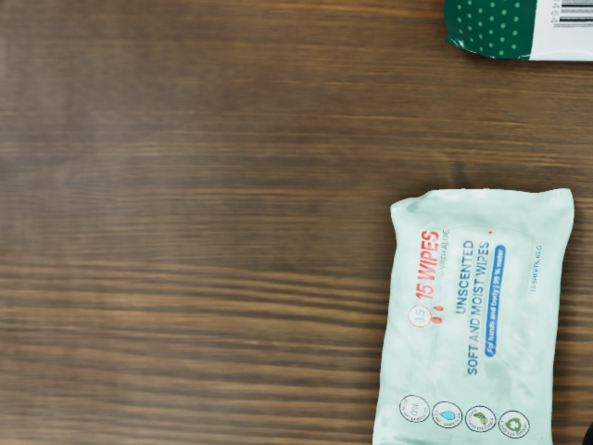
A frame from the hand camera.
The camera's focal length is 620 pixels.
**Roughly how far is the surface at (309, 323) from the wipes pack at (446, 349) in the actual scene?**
Somewhere around 6.4 cm.

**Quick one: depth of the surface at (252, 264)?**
Roughly 28.9 cm from the viewpoint.

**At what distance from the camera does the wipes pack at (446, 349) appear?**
That's 27.6 cm.

